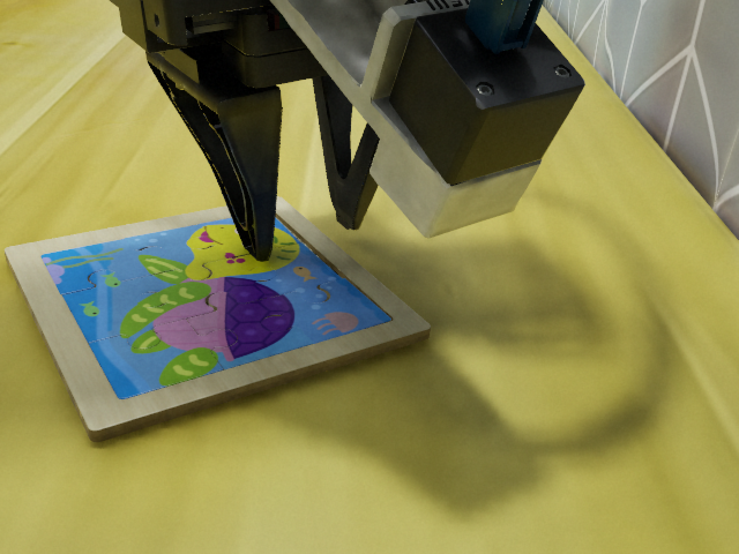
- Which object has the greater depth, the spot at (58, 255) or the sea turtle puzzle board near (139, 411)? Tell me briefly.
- Farther: the spot at (58, 255)
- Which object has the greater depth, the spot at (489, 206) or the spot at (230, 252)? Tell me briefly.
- Farther: the spot at (230, 252)
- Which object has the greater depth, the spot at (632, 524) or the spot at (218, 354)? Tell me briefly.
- Farther: the spot at (218, 354)
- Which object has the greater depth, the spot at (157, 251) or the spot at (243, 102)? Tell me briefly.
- Farther: the spot at (157, 251)
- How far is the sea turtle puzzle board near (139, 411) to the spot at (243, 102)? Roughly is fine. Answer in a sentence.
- It comes to 9 centimeters.
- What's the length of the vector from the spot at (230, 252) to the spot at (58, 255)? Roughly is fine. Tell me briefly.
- approx 6 centimeters
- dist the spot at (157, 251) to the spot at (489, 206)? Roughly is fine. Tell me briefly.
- Roughly 14 centimeters.
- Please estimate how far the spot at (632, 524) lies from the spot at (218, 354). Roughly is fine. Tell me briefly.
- roughly 12 centimeters
